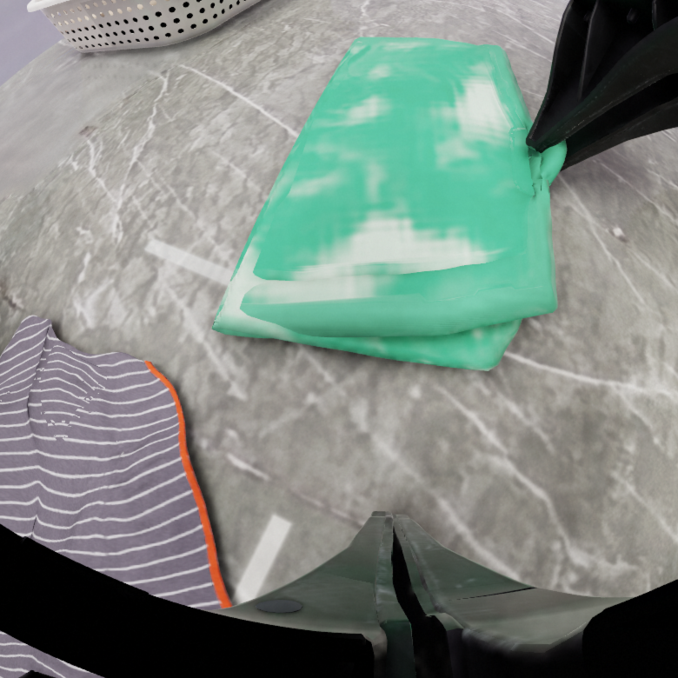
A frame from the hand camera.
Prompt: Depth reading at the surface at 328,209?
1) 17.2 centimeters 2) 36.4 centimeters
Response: 1) 17.2 centimeters

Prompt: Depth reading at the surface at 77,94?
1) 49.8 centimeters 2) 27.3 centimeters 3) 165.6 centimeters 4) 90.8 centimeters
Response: 2) 27.3 centimeters

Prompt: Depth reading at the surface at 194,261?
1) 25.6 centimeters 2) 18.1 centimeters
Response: 2) 18.1 centimeters

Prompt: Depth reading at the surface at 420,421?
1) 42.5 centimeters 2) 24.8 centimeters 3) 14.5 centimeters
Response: 3) 14.5 centimeters

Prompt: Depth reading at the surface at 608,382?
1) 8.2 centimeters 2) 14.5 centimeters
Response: 2) 14.5 centimeters

